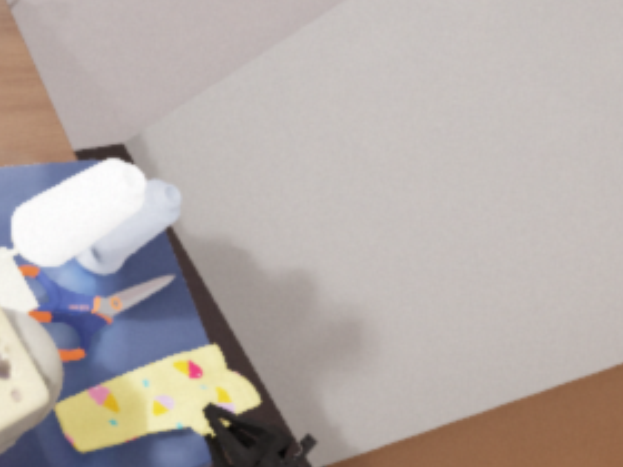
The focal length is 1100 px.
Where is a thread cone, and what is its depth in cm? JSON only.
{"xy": [92, 196], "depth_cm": 73.5}
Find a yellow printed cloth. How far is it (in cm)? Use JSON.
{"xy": [110, 419], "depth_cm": 99.8}
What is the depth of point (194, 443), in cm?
108.4
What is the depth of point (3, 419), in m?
0.682
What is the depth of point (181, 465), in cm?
106.0
